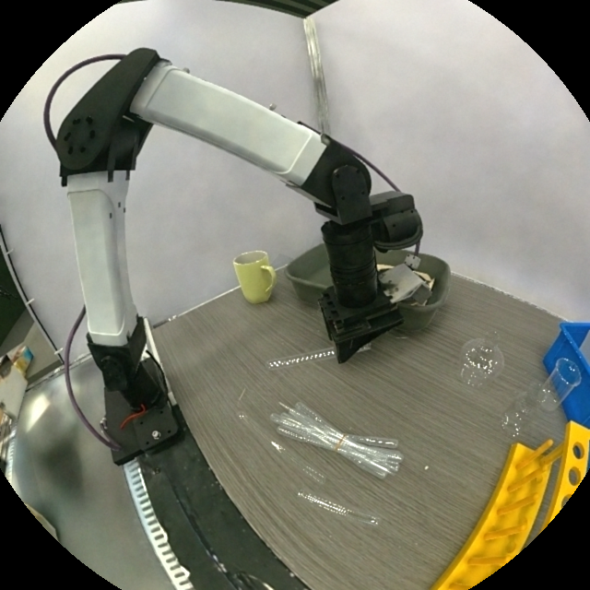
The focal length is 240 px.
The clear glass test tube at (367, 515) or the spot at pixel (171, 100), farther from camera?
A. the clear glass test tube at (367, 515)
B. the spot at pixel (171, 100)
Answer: A
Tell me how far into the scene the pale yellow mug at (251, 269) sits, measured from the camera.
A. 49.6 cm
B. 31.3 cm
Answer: A
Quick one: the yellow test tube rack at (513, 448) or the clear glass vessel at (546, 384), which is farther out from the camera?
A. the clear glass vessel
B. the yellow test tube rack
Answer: A
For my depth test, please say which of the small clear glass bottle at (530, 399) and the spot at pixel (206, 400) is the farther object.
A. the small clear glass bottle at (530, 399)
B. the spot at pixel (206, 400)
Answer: B
